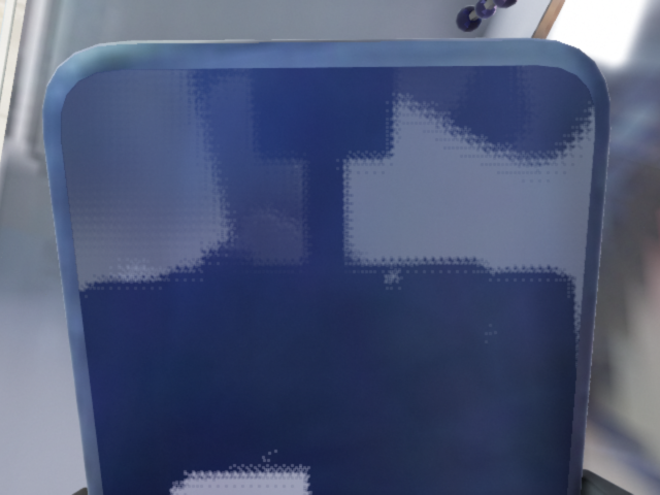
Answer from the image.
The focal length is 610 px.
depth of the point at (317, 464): 3.8 inches
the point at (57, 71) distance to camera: 3.3 inches
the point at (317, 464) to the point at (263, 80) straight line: 2.3 inches
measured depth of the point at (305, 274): 3.5 inches
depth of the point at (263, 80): 3.3 inches
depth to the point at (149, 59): 3.3 inches
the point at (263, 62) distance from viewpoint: 3.3 inches
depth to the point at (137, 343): 3.6 inches
